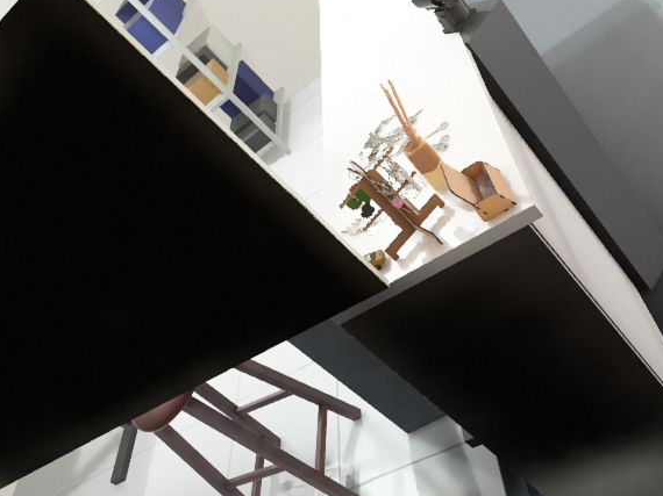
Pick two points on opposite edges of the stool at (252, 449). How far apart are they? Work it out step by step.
Real span ≈ 41.9 cm
Edge pixels: (220, 493), (303, 382)
Apparent span = √((303 − 220)² + (493 − 382)²) = 139 px
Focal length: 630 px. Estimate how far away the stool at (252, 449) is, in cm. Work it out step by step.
Distance = focal length × real span ÷ apparent span = 630 × 41.9 ÷ 139 = 189.9 cm
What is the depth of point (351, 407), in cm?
208.9
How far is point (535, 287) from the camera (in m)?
1.063
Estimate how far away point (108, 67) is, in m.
0.812
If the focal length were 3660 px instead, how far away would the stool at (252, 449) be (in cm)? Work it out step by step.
Distance = focal length × real span ÷ apparent span = 3660 × 41.9 ÷ 139 = 1103.3 cm
